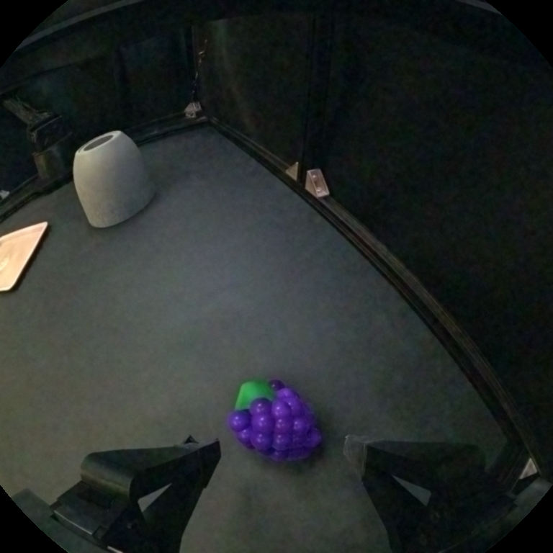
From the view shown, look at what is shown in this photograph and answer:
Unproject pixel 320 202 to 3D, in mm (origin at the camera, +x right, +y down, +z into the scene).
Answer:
(55, -92, 286)

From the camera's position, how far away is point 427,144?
0.532 feet

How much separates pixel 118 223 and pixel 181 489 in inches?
12.87

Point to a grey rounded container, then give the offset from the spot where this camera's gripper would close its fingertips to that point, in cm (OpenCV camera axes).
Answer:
[106, 183], offset (-22.2, -21.0, 12.9)

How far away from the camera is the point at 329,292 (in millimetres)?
225

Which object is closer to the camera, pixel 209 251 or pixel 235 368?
pixel 235 368

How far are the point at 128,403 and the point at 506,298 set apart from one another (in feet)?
1.098

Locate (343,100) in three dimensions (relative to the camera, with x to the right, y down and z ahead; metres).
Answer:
(0.086, -0.228, 0.242)

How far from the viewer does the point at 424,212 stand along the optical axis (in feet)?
0.641

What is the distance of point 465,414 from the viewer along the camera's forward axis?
145mm

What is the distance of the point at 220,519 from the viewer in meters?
0.103

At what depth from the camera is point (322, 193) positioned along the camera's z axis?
29.3 centimetres

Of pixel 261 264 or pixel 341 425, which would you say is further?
pixel 261 264

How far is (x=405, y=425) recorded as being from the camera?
0.147 m

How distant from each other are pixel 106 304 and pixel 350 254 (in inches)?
10.70

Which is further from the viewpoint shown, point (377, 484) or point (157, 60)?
point (157, 60)

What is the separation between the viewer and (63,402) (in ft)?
0.453

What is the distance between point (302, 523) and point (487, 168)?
298 mm
